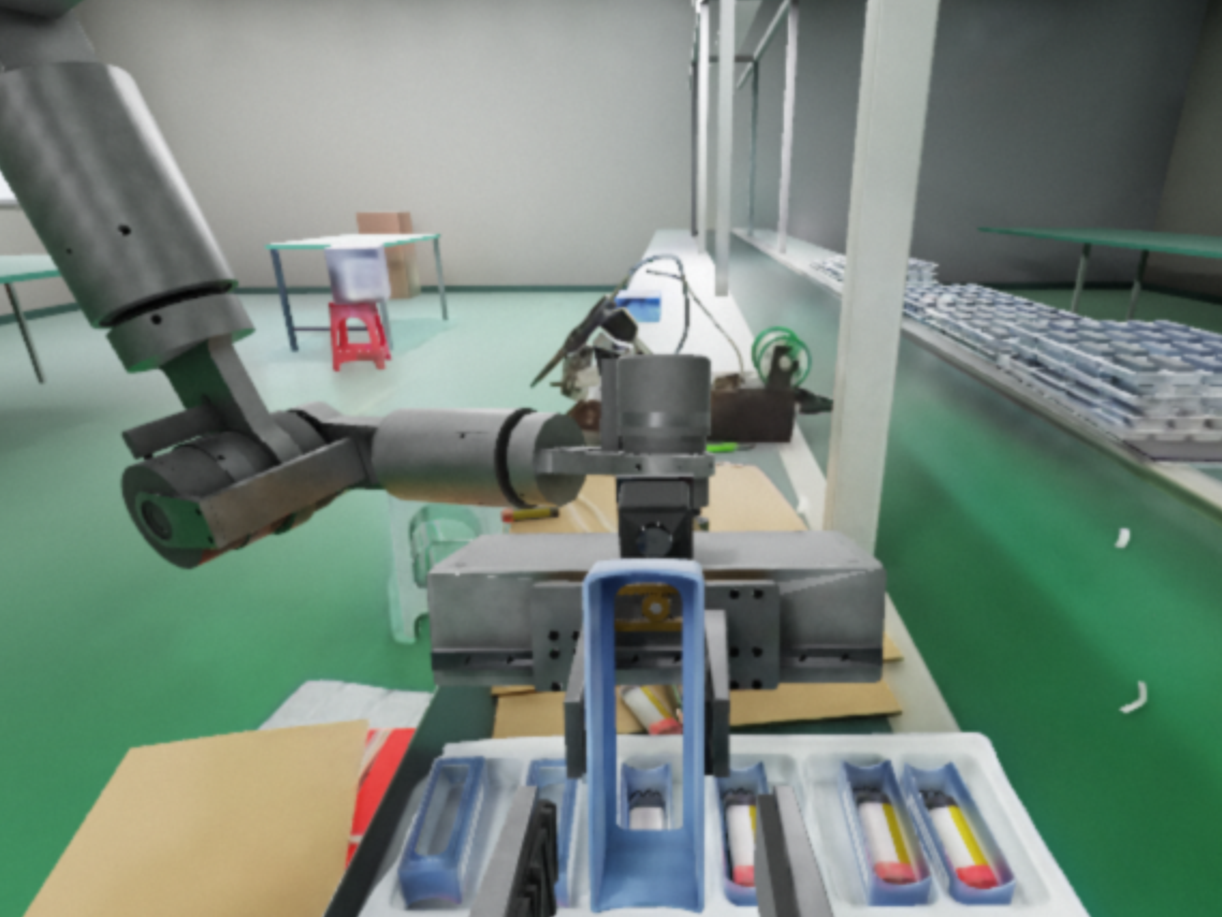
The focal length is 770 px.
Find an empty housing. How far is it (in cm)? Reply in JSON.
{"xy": [456, 860], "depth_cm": 34.9}
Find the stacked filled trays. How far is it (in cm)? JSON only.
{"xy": [1180, 348], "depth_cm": 119.0}
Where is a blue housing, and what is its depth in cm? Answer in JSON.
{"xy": [619, 860], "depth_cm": 19.7}
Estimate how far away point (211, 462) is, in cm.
52.2
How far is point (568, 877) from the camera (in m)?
0.349
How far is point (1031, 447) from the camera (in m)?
1.081
